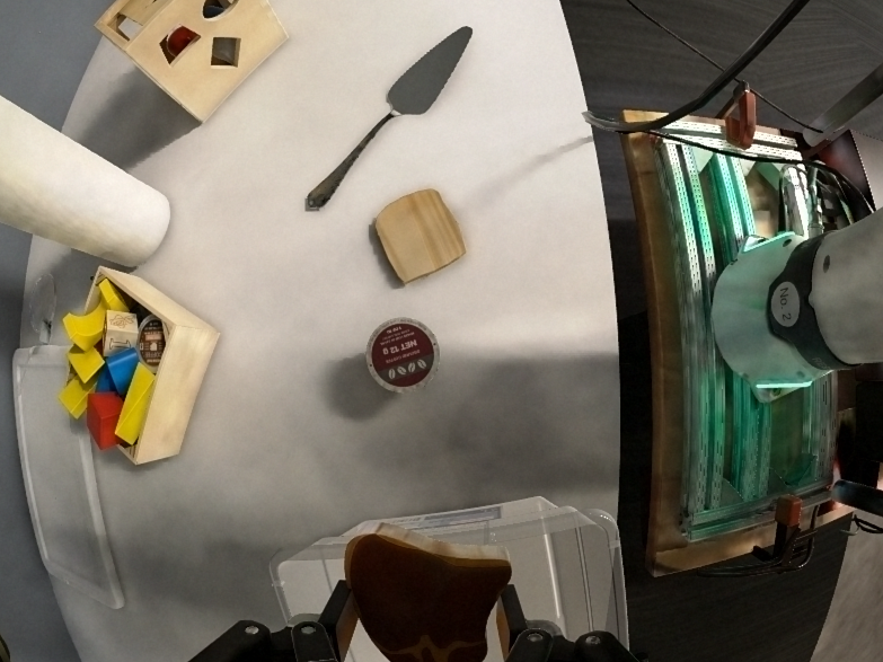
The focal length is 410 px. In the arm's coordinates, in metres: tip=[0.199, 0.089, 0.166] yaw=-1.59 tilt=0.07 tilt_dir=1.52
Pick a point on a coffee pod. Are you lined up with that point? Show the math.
Coffee pod: pixel (400, 345)
Going straight down, the gripper lands at: (440, 538)
Offset right in the image ≈ -0.029 m
Offset up in the image ≈ 0.116 m
Image right, in the arm's axes = (cos(yaw), sin(yaw)) = (cos(-1.59), sin(-1.59)) = (-0.019, -1.000)
Image up, in the arm's axes = (-sin(yaw), cos(yaw)) = (1.000, -0.019)
Move = offset right · image right + offset up · image up = -0.029 · (-0.019, -1.000) + 0.116 · (1.000, -0.019) = (0.117, 0.027) m
Target = tip + move = (0.199, 0.089) + (0.117, 0.027) = (0.316, 0.116) m
Length of the move = √(0.117² + 0.027²) = 0.120 m
Lined up (within 0.02 m)? 0.120 ≥ 0.02, so no
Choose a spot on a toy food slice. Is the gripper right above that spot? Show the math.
Toy food slice: pixel (422, 232)
Going straight down, the gripper lands at: (440, 538)
Offset right in the image ≈ -0.021 m
Offset up in the image ≈ 0.206 m
Image right, in the arm's axes = (cos(yaw), sin(yaw)) = (cos(-1.59), sin(-1.59)) = (-0.019, -1.000)
Image up, in the arm's axes = (-sin(yaw), cos(yaw)) = (1.000, -0.019)
Move = offset right · image right + offset up · image up = -0.021 · (-0.019, -1.000) + 0.206 · (1.000, -0.019) = (0.206, 0.017) m
Target = tip + move = (0.199, 0.089) + (0.206, 0.017) = (0.405, 0.106) m
Length of the move = √(0.206² + 0.017²) = 0.207 m
Lined up (within 0.02 m)? 0.207 ≥ 0.02, so no
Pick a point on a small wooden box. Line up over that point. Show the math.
Small wooden box: pixel (187, 335)
Going straight down, the gripper lands at: (440, 538)
Offset right in the image ≈ -0.207 m
Offset up in the image ≈ 0.121 m
Image right, in the arm's axes = (cos(yaw), sin(yaw)) = (cos(-1.59), sin(-1.59)) = (-0.019, -1.000)
Image up, in the arm's axes = (-sin(yaw), cos(yaw)) = (1.000, -0.019)
Move = offset right · image right + offset up · image up = -0.207 · (-0.019, -1.000) + 0.121 · (1.000, -0.019) = (0.125, 0.205) m
Target = tip + move = (0.199, 0.089) + (0.125, 0.205) = (0.324, 0.294) m
Length of the move = √(0.125² + 0.205²) = 0.240 m
Lined up to begin with (within 0.02 m)? 0.240 ≥ 0.02, so no
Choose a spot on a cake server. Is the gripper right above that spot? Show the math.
Cake server: pixel (422, 86)
Going straight down, the gripper lands at: (440, 538)
Offset right in the image ≈ -0.024 m
Offset up in the image ≈ 0.353 m
Image right, in the arm's axes = (cos(yaw), sin(yaw)) = (cos(-1.59), sin(-1.59)) = (-0.019, -1.000)
Image up, in the arm's axes = (-sin(yaw), cos(yaw)) = (1.000, -0.019)
Move = offset right · image right + offset up · image up = -0.024 · (-0.019, -1.000) + 0.353 · (1.000, -0.019) = (0.353, 0.017) m
Target = tip + move = (0.199, 0.089) + (0.353, 0.017) = (0.552, 0.106) m
Length of the move = √(0.353² + 0.017²) = 0.353 m
Lined up (within 0.02 m)? 0.353 ≥ 0.02, so no
